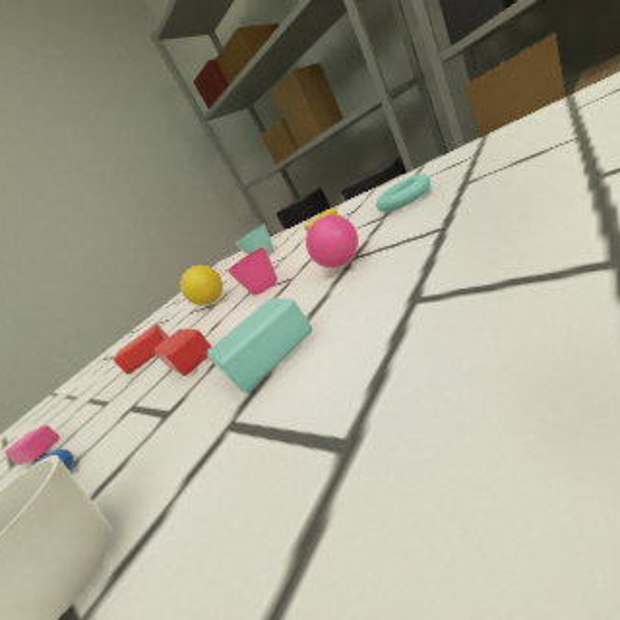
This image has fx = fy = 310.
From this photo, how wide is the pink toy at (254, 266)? 0.035 meters
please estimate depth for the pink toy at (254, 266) 0.287 meters
